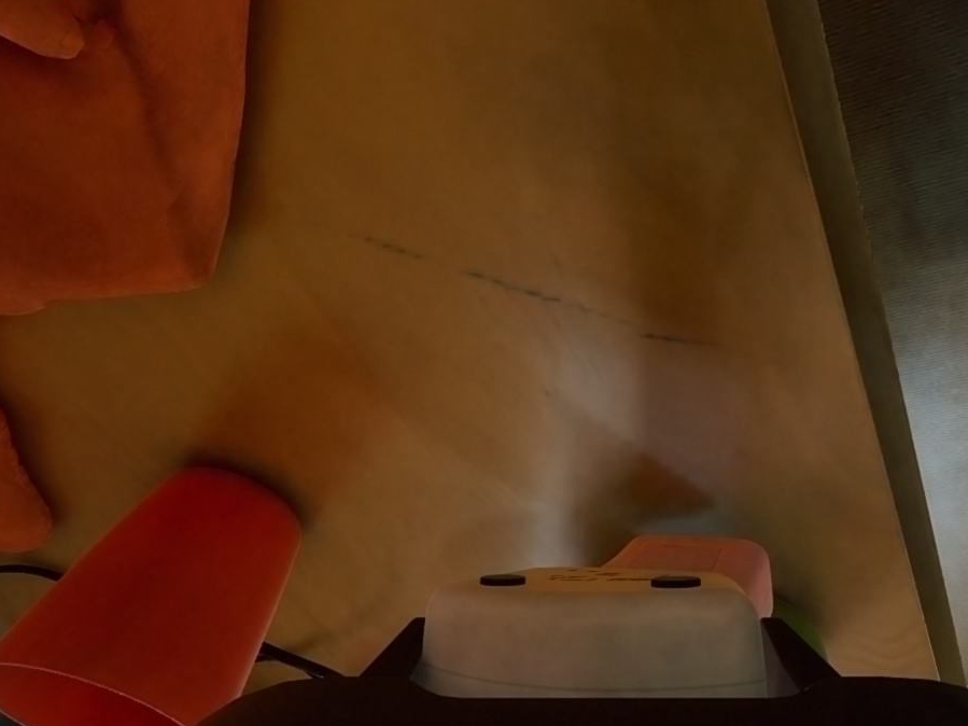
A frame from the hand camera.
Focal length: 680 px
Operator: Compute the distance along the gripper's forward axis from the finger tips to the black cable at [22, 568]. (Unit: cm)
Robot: 17.0 cm
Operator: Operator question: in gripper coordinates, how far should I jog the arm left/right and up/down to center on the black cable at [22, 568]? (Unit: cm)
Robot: left by 27.8 cm / down by 11.7 cm
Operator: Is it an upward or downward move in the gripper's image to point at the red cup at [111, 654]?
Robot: down
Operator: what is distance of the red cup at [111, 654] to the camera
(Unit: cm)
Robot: 19.9 cm
